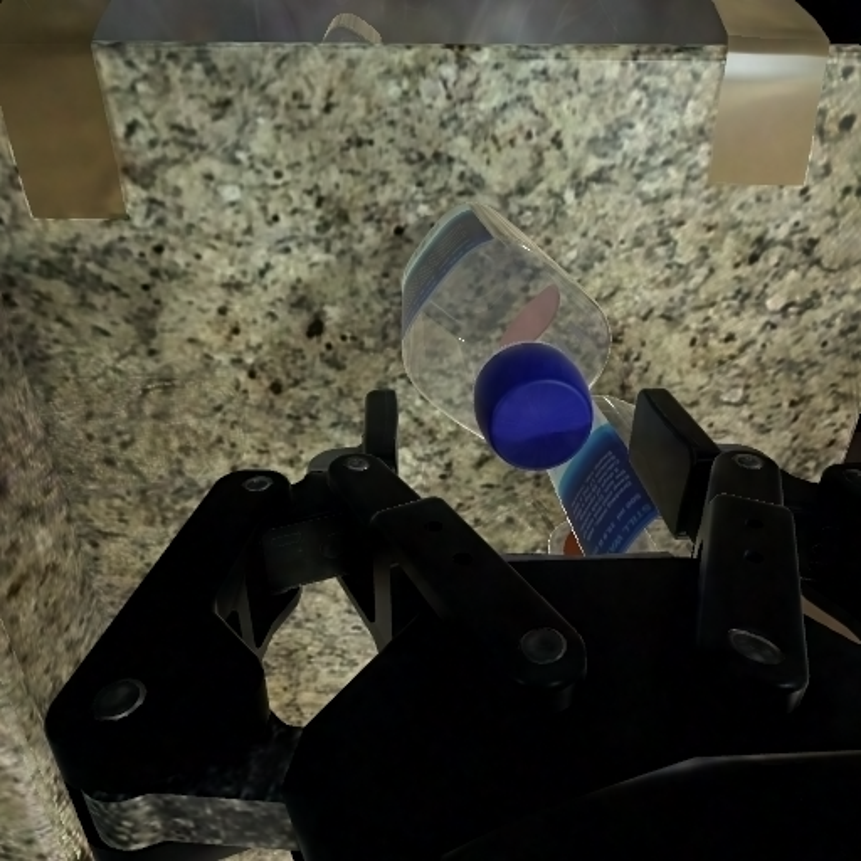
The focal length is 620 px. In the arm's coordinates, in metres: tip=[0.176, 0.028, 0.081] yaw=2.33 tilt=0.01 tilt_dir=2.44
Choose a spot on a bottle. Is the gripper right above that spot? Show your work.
Bottle: pixel (475, 298)
Spot straight below the gripper: (459, 281)
Offset right in the image ≈ -0.008 m (measured parallel to the ground, though from here the point appears right of the landing spot)
Offset up in the image ≈ 0.026 m (measured parallel to the ground, though from here the point appears below the landing spot)
Image right, in the arm's axes = (cos(yaw), sin(yaw)) = (cos(2.33), sin(2.33)) = (-0.688, 0.725)
Image up, in the arm's axes = (-sin(yaw), cos(yaw)) = (-0.725, -0.688)
Move = offset right * image right + offset up * image up = -0.008 * (-0.688, 0.725) + 0.026 * (-0.725, -0.688) = (-0.013, -0.024) m
Target = tip + move = (0.176, 0.028) + (-0.013, -0.024) = (0.163, 0.004) m
Length of the move = sqrt((-0.013)^2 + (-0.024)^2) = 0.027 m
Lined up (within 0.02 m)? 0.027 >= 0.02, so no
